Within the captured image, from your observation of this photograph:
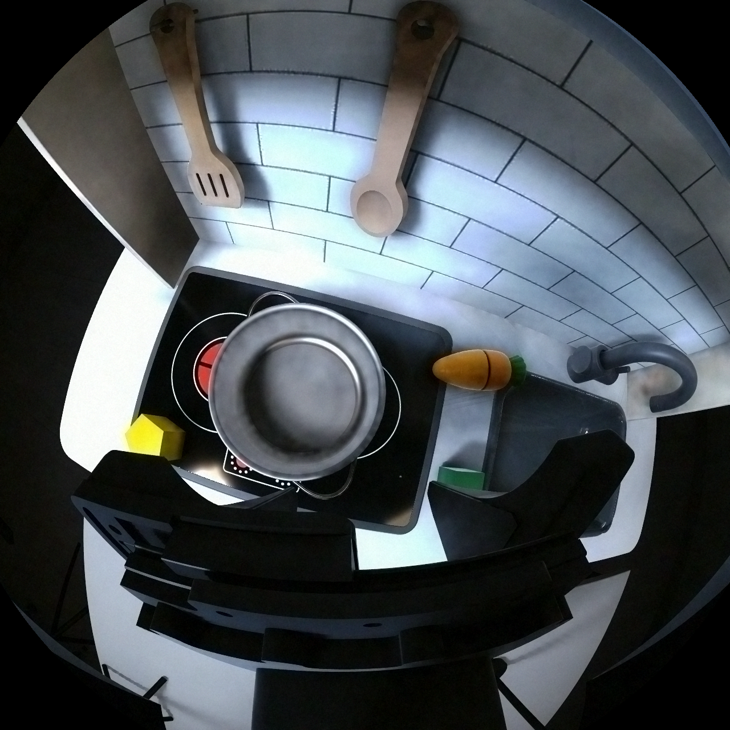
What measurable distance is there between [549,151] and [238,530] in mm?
193

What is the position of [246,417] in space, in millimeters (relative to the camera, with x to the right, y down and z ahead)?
(-99, 43, 228)

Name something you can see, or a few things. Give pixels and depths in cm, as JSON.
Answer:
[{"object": "wooden spoon", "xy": [380, 187], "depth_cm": 14.3}, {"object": "carrot", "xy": [474, 361], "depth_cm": 23.4}, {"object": "tap spout", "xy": [609, 359], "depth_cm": 23.0}, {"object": "yellow block", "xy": [153, 433], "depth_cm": 17.7}, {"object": "wooden slotted spatula", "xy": [207, 166], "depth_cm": 13.8}, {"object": "silver metal pot", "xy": [282, 416], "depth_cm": 23.3}]

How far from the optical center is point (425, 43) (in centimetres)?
5.8

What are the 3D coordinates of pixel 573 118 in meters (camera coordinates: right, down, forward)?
(0.100, -0.119, 0.079)

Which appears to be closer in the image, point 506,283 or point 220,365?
point 220,365

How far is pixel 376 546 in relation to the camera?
8.72 inches

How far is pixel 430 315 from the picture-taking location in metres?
0.277

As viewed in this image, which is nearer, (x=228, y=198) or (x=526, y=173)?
(x=526, y=173)

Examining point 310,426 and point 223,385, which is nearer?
point 223,385

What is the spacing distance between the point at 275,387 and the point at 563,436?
37.1cm

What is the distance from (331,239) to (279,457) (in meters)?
0.187

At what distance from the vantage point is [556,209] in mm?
138

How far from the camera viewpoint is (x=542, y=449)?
1.061 ft

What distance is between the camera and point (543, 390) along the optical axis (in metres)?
0.286

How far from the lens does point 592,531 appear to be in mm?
243

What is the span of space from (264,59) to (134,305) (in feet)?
0.858

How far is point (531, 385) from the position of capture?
0.282m
